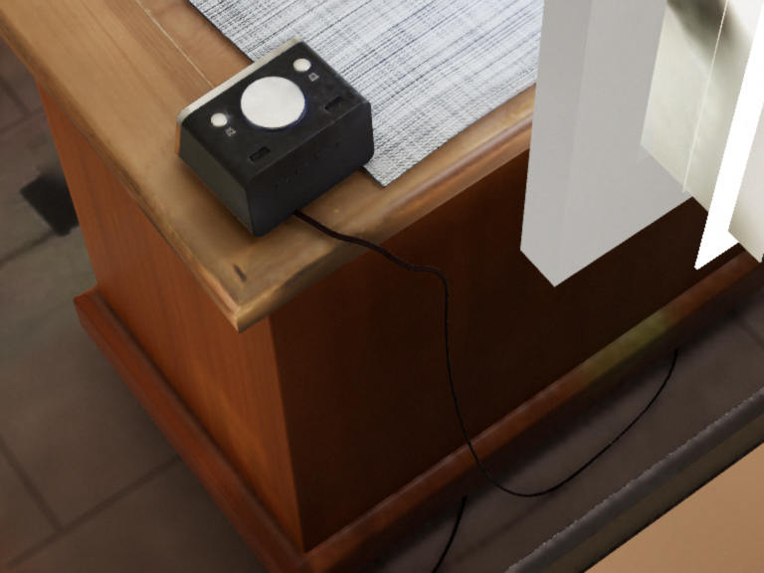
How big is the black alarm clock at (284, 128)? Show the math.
Actual span ≈ 11.1 cm
Opposite edges: (205, 184), (350, 83)
Apparent span = √((350 - 205)² + (184 - 83)²) = 177 px
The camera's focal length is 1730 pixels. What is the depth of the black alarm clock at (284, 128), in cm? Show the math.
Distance = focal length × actual span / apparent span = 1730 × 11.1 / 177 = 108.5 cm
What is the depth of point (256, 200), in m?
1.052
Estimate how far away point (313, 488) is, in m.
1.445
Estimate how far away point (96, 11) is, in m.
1.187
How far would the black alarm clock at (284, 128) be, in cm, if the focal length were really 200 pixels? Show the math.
Distance = focal length × actual span / apparent span = 200 × 11.1 / 177 = 12.5 cm
